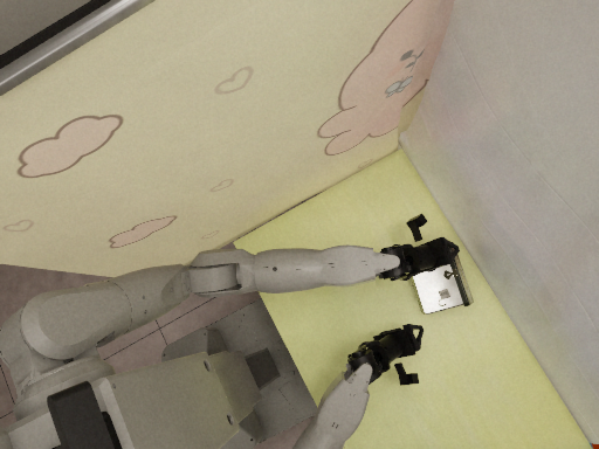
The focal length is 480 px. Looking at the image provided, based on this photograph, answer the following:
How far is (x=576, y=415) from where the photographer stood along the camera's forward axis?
1256 mm

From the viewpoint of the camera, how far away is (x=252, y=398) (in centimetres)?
138.4

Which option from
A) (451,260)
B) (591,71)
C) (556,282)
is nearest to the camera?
(591,71)

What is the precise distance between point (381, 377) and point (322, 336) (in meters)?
0.203

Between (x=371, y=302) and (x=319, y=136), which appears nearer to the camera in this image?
(x=319, y=136)

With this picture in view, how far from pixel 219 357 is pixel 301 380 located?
66.9 cm

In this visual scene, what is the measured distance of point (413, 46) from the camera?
0.930 metres

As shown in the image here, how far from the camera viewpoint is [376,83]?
965 mm

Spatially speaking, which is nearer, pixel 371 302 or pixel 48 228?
pixel 48 228

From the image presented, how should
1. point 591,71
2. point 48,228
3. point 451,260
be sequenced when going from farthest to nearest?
point 451,260, point 48,228, point 591,71

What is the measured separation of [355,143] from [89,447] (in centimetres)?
89.7

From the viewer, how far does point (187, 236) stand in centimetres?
126.7

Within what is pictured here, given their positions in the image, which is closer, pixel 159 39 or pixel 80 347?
pixel 159 39

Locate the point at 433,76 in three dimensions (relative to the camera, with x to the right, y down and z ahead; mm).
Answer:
(297, -329, 1061)

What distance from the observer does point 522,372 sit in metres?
1.306

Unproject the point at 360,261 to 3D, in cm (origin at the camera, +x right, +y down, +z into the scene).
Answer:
(13.7, 8.2, 106.8)

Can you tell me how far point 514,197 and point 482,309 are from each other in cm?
50.6

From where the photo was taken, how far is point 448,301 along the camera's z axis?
1.365 meters

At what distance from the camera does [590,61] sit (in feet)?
1.764

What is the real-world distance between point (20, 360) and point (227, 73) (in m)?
0.550

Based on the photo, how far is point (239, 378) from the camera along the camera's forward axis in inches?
53.74

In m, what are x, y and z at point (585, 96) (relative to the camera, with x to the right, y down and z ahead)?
(0.347, -0.156, 0.581)

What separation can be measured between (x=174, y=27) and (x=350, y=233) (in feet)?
3.170
